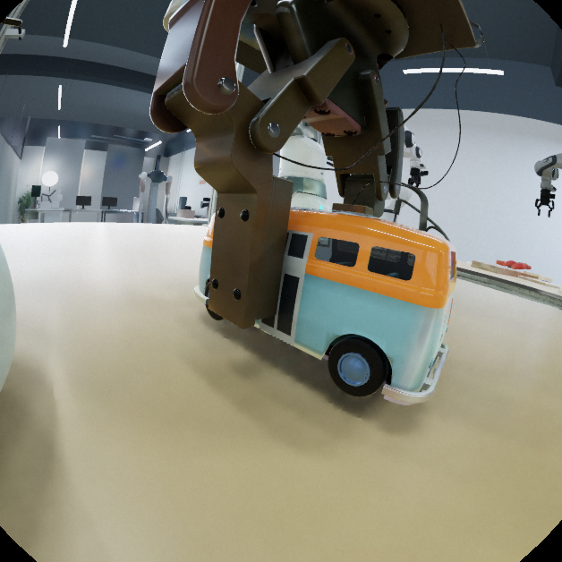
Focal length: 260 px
Operator: closer one? the spot at (208, 152) / the spot at (200, 330)
Robot: spot at (208, 152)
Operator: Which is the more distant of the spot at (472, 354) and the spot at (433, 428)?
Robot: spot at (472, 354)
Operator: For this photo, is the spot at (86, 295) or the spot at (94, 377) closer to the camera?
Robot: spot at (94, 377)
Operator: Find the distance between the spot at (375, 32) and the camera. [metres] Digits only.
Robot: 0.074
Operator: Tell me the distance between the spot at (375, 32) and the spot at (472, 354). [metres] Digits only.
Robot: 0.183
Operator: Estimate the true distance between the spot at (433, 428) and the spot at (94, 377). [metres] Digits only.
Robot: 0.118
